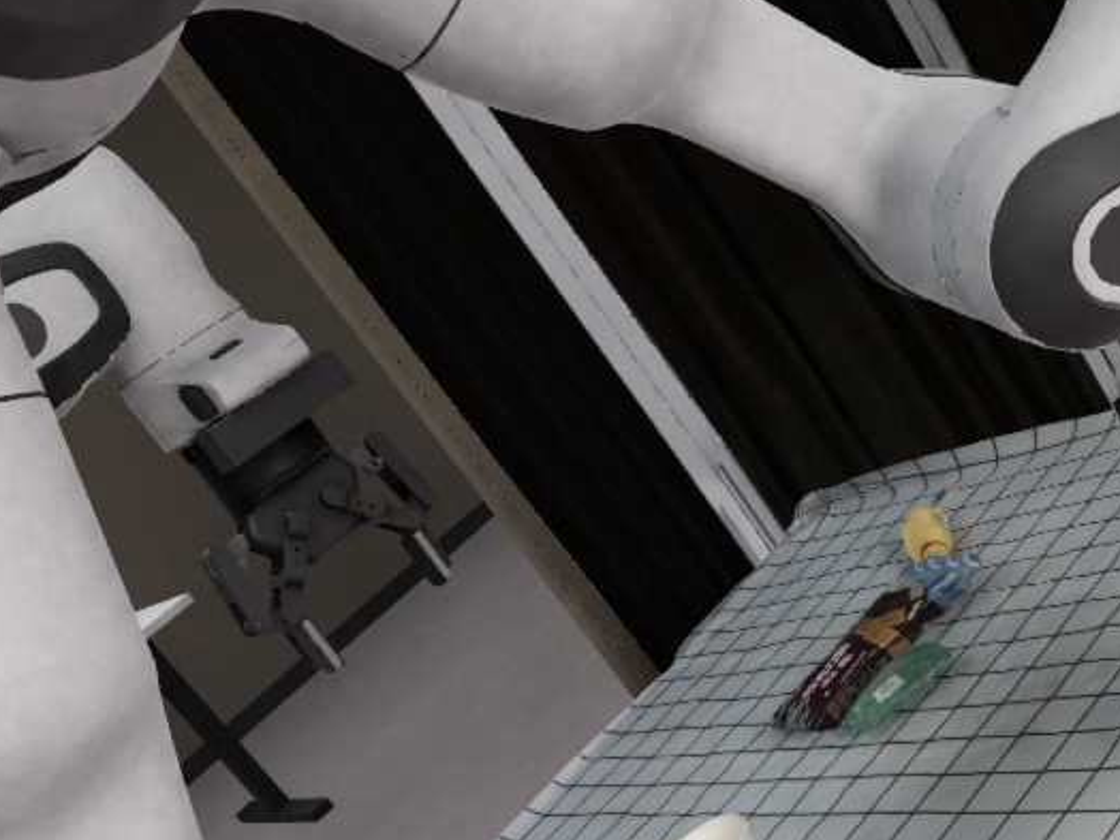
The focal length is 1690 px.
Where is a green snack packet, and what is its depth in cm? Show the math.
Position in the image: (881, 687)
Endpoints: (846, 728), (939, 643)
Size in the image = √((939 - 846)² + (728 - 643)²) = 126 px
True size ≈ 9.7 cm
Distance from the camera = focal length × true size / size in the image = 1690 × 9.7 / 126 = 130.1 cm
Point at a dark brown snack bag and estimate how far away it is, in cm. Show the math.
Position in the image: (888, 616)
Endpoints: (794, 728), (958, 555)
Size in the image = √((958 - 794)² + (728 - 555)²) = 238 px
True size ≈ 19.9 cm
Distance from the camera = focal length × true size / size in the image = 1690 × 19.9 / 238 = 141.3 cm
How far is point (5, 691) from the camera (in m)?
0.428
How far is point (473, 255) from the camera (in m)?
1.979
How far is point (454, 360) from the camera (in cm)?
221.2
